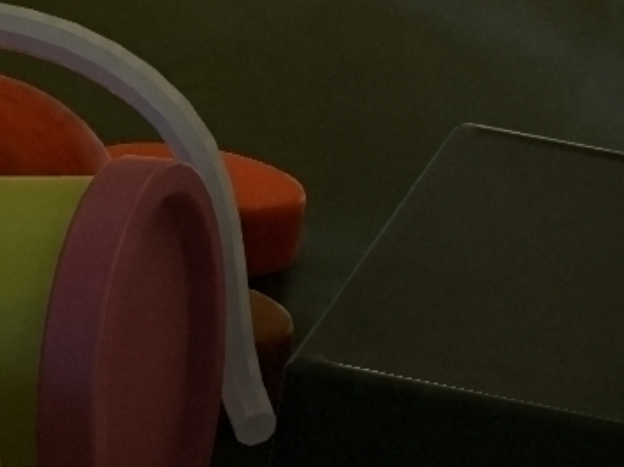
The camera is separated from point (496,285) by 524 mm.
The depth of point (88,265) is 453 mm.
Point (102,302) has a depth from the camera of 451 mm.
Between point (565,183) and point (51,355), the one that lies farther from the camera is point (565,183).
The distance from point (496,285) to point (88,265) is 86 mm.
